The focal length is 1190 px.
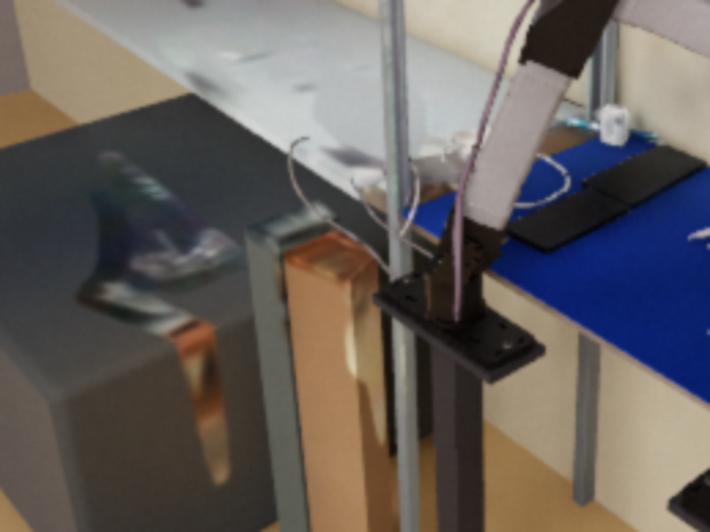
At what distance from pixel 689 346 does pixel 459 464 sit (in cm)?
31.8

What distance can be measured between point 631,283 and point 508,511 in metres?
0.884

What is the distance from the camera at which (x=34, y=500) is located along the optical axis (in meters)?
2.124

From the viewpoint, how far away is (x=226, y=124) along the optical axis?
2.554 m

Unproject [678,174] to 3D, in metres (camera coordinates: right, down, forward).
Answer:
(0.448, -0.125, 1.598)

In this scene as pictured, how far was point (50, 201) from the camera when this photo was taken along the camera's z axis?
7.567ft

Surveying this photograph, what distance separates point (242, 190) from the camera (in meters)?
2.298

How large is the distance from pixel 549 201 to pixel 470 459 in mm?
364

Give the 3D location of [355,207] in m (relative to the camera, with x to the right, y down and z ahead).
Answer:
(0.005, -0.109, 2.216)

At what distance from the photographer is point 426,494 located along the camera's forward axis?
222.5 centimetres

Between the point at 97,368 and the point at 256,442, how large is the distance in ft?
1.128

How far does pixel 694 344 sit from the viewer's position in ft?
4.202

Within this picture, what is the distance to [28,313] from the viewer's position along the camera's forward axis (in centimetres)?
198.8

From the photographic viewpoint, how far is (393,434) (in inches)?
89.74

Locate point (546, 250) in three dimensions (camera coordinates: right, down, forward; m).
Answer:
(0.238, -0.018, 1.455)

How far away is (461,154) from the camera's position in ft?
5.449

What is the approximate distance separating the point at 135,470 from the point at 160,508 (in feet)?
0.326
